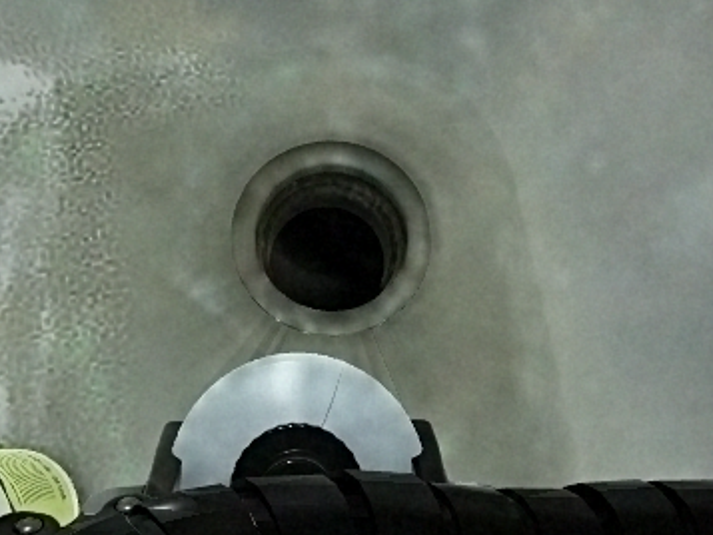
What depth would a depth sensor at the camera report for the point at x=238, y=442?
A: 17.8 cm B: 36.4 cm
A: 17.8 cm
i need the depth for the point at x=254, y=494
A: 15.9 cm B: 10.8 cm
B: 10.8 cm
Does the point at x=186, y=474 sit beyond the 11 cm mark from the camera?
A: Yes B: No
A: Yes
Is the point at x=386, y=530 less than 8 cm away from where the picture was taken?
A: No B: Yes
A: No
Estimate the distance that separates the point at x=412, y=214 and the point at x=186, y=474.
A: 29.5 cm B: 56.2 cm
A: 29.5 cm
Find the distance between the point at x=412, y=214 and the camera.
A: 28.9 cm B: 45.6 cm
B: 45.6 cm
